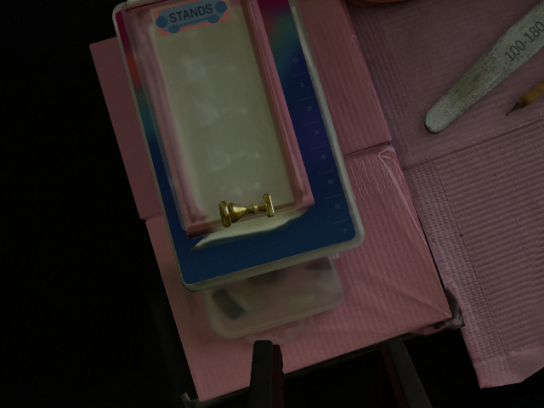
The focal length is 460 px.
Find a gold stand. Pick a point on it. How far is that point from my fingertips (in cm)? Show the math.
Where the fingertips would meet: pixel (327, 365), depth ≈ 13.9 cm
Gold stand: pixel (227, 217), depth ≈ 21.7 cm
Ahead = object depth − fingertip depth = 21.7 − 13.9 = 7.8 cm
Right of the fingertips ≈ -3.8 cm
Down from the fingertips ≈ -4.2 cm
Straight-line distance = √(ahead² + right² + down²) = √(7.8² + (-3.8)² + (-4.2)²) = 9.6 cm
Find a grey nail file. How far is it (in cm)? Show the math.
Pixel: (528, 36)
Opposite edges: (479, 58), (501, 82)
Apparent size = √((501 − 479)² + (82 − 58)²) = 33 px
Actual size ≈ 2.2 cm
Distance from the camera = focal length × actual size ÷ apparent size = 460 × 2.2 ÷ 33 = 30.7 cm
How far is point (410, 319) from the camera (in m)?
0.286
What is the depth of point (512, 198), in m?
0.313
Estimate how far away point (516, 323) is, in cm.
30.5
